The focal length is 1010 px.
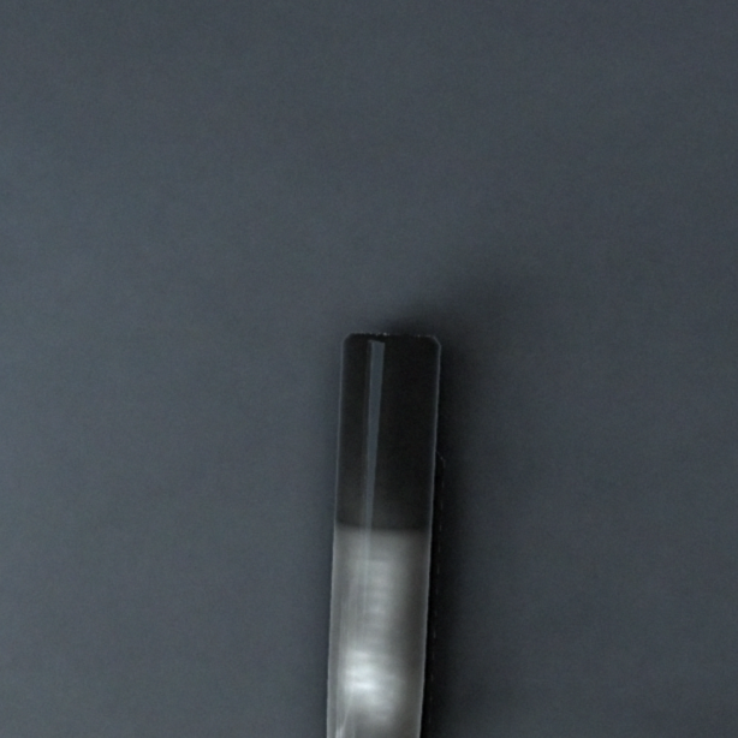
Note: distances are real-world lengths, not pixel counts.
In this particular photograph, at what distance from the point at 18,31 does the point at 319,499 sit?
7.0 cm

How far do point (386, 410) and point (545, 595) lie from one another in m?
0.033

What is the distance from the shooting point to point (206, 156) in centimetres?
12.5

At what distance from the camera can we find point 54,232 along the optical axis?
126mm

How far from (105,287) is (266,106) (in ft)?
0.099

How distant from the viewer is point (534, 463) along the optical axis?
0.411 feet

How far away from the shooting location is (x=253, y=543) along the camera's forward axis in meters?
0.127

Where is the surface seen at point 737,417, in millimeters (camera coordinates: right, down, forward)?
(45, 6, 124)

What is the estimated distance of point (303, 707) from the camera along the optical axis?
0.127 metres

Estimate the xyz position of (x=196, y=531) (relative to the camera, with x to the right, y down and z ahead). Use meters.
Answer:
(-0.022, 0.020, 0.127)

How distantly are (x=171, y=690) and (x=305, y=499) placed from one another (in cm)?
3.0

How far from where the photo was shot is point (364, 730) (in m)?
0.115

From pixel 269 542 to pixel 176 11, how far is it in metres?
0.067

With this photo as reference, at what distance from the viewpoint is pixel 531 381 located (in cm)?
12.5

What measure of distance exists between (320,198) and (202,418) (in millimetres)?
31

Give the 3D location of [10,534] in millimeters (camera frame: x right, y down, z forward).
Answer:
(-46, 21, 127)

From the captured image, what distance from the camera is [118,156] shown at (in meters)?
0.125

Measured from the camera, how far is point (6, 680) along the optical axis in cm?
12.8
